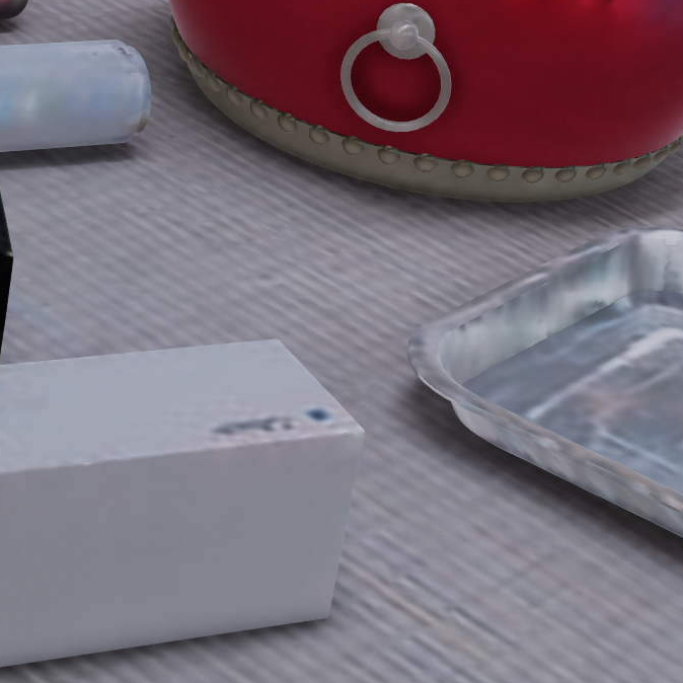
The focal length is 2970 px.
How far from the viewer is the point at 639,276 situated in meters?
1.087

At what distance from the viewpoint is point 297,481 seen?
2.727 ft

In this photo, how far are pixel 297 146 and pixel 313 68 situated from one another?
0.143ft

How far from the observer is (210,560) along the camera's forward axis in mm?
830

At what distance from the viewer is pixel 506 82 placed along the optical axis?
1.095 meters

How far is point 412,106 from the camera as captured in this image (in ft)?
3.618

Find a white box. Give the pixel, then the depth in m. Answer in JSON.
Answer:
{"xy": [29, 527], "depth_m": 0.794}

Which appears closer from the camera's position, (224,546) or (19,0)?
(224,546)

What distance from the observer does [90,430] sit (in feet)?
2.650

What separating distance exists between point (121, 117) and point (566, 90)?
0.167 meters

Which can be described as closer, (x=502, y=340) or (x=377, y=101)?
(x=502, y=340)

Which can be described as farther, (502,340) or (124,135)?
(124,135)

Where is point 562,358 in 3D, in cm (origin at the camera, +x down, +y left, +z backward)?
(0.6, -7.7, -103.5)

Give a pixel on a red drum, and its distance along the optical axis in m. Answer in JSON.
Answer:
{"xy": [403, 32], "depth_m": 1.079}

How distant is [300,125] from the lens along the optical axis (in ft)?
3.712

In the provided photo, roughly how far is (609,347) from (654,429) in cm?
5.8

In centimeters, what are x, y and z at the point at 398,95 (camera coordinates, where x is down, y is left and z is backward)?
(-9.1, -2.1, -110.1)

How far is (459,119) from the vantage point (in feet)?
3.622

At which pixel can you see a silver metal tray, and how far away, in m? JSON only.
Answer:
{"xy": [661, 382], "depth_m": 1.031}

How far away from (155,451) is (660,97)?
386mm
